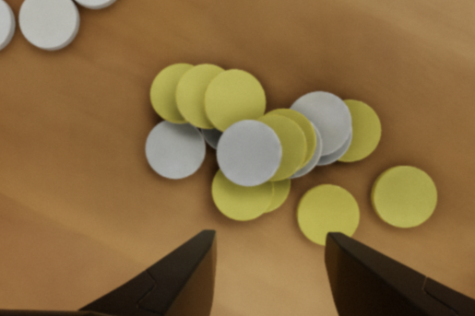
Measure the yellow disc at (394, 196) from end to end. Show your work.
Physical size ≈ 2.9 cm
Endpoints: (371, 196), (437, 196)
Size in pixels = 437 − 371 = 66 px
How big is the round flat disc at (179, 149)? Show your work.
Physical size ≈ 2.8 cm
Endpoints: (145, 149), (205, 149)
Size in pixels = 205 − 145 = 60 px
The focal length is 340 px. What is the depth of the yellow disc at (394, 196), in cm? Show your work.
Depth = focal length × physical size ÷ size in pixels = 340 × 2.9 ÷ 66 = 14.9 cm
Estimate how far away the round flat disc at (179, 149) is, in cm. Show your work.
Depth = focal length × physical size ÷ size in pixels = 340 × 2.8 ÷ 60 = 15.9 cm
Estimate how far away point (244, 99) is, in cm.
15.0
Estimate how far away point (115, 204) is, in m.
0.165
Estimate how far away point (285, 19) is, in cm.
15.9
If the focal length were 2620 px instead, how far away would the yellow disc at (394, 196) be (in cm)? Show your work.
Depth = focal length × physical size ÷ size in pixels = 2620 × 2.9 ÷ 66 = 115.1 cm
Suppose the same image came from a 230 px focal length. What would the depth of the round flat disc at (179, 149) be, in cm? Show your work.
Depth = focal length × physical size ÷ size in pixels = 230 × 2.8 ÷ 60 = 10.7 cm
